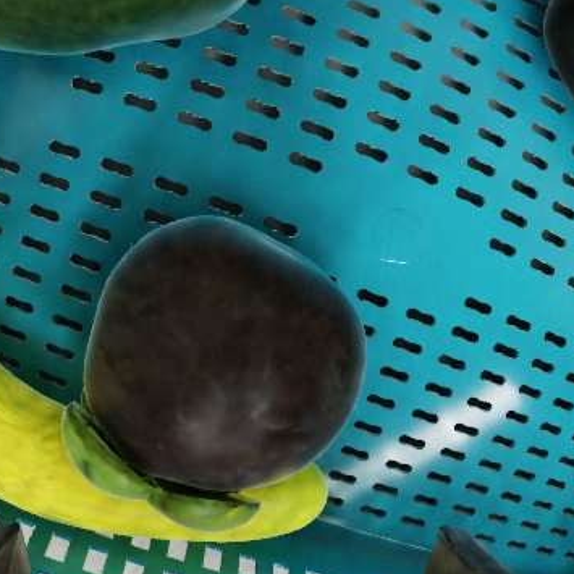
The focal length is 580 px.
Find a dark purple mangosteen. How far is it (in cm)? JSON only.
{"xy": [243, 312], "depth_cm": 10.0}
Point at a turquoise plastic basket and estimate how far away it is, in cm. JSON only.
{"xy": [384, 233], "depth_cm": 14.8}
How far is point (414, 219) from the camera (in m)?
0.15
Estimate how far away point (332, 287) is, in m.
0.12
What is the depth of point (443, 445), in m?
0.17
